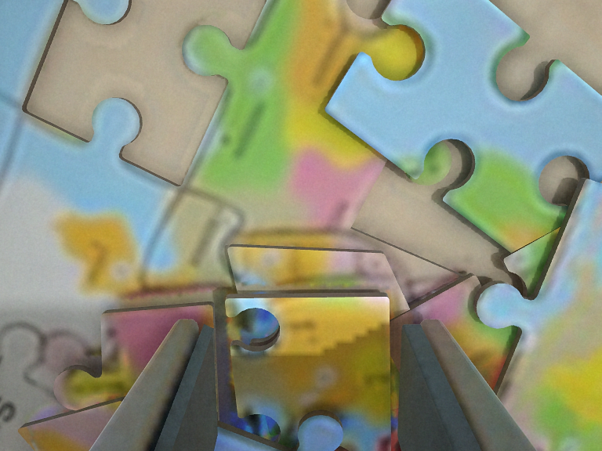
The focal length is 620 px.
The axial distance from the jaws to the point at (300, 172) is 9 millimetres.
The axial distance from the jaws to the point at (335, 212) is 9 millimetres.
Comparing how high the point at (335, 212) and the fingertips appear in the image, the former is higher.
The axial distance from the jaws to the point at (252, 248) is 7 millimetres.
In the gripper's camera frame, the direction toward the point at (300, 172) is up.
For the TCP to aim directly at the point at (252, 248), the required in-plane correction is 10 millimetres to the left and 22 millimetres up.
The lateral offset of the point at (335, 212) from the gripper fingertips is 5 millimetres to the right.
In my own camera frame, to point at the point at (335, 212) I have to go up.
